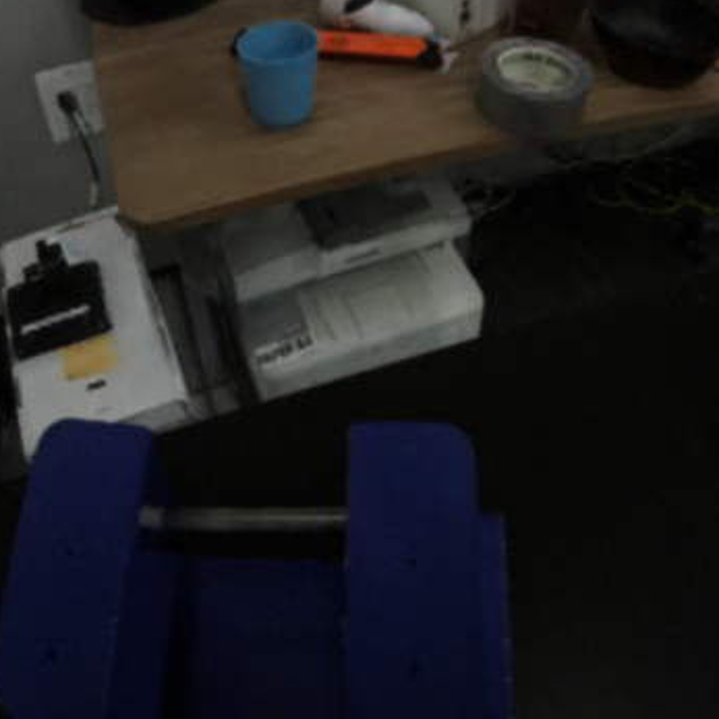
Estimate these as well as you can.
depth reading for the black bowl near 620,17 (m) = 0.846
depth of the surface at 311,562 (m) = 0.231
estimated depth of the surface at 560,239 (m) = 1.670
